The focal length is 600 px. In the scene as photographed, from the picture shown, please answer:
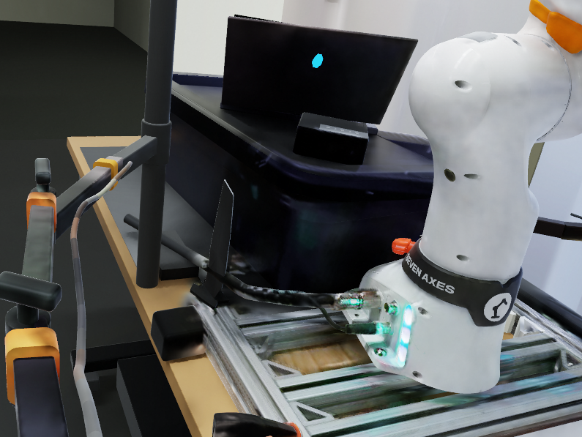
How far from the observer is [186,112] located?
1.066 meters

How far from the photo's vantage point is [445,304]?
689 millimetres

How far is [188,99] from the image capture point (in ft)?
3.522

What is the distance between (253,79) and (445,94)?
22.26 inches

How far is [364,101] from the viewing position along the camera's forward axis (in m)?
1.100

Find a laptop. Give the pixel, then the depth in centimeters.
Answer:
(370,68), 102.6 centimeters

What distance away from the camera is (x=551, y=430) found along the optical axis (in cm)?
77.2

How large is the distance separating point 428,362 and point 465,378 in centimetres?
4.3

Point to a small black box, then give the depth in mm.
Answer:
(342,149), 929 mm

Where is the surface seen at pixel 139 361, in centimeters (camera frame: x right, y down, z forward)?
(-39.5, 37.2, 153.9)

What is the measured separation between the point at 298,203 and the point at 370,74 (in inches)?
12.45

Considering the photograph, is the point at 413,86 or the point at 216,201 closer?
the point at 413,86

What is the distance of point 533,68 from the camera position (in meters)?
0.567

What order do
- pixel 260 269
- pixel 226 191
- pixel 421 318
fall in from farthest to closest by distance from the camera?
pixel 260 269
pixel 226 191
pixel 421 318

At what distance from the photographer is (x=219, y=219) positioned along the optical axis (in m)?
0.865

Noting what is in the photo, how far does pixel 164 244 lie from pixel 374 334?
0.424m

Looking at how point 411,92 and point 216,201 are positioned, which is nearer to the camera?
point 411,92

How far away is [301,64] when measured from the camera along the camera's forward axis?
1026mm

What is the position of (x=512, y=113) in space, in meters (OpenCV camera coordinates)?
(0.197, -0.095, 0.563)
